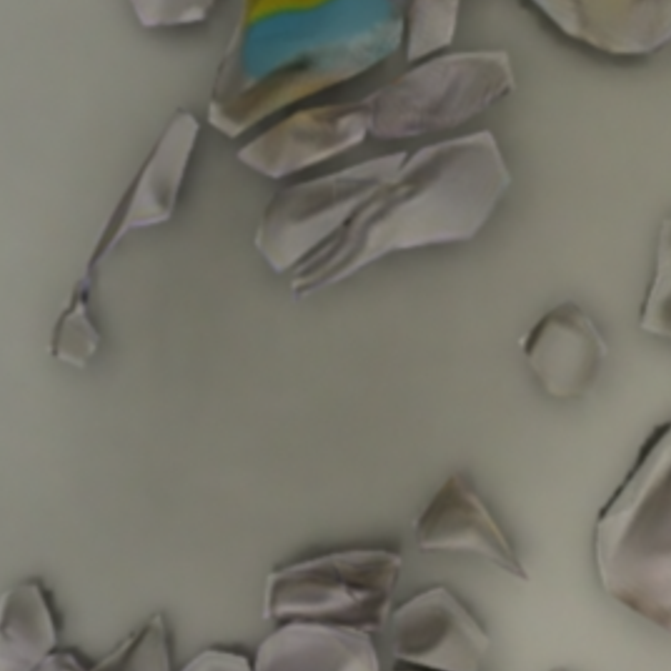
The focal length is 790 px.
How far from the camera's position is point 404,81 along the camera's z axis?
0.174m

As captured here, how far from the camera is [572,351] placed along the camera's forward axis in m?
0.163

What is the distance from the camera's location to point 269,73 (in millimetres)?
173

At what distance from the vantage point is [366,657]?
16.7 centimetres

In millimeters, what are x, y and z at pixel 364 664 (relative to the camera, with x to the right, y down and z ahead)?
(4, 73, 166)

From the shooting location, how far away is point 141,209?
0.616ft

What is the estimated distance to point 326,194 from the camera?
6.92 inches

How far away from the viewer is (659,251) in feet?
0.532

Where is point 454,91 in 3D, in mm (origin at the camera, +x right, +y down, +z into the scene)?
(26, -54, 169)

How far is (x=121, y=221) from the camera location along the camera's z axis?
0.191m

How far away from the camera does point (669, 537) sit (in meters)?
0.152

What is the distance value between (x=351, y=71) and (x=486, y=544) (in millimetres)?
109

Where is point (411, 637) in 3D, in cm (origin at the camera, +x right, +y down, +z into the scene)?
(1.5, 6.8, 16.8)
